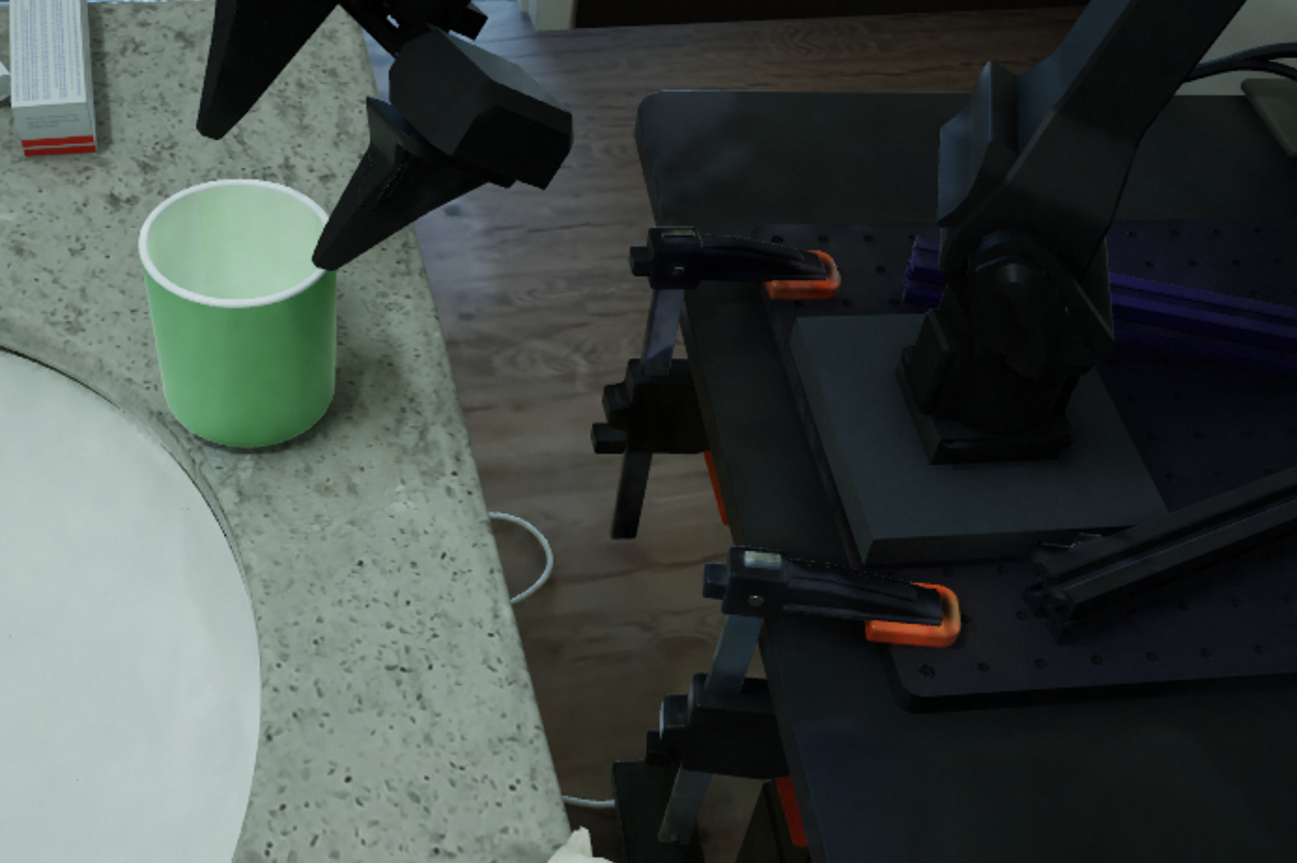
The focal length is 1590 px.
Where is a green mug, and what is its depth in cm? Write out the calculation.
Position in the image: (242, 279)
Endpoints: (226, 179), (262, 446)
Apparent span = sqrt((262 - 226)^2 + (446 - 179)^2) = 269 px
Actual span: about 10.9 cm
Distance = focal length * actual span / apparent span = 1590 * 10.9 / 269 = 64.4 cm
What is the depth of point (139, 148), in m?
0.786
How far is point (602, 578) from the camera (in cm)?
173.4
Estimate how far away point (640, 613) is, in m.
1.708
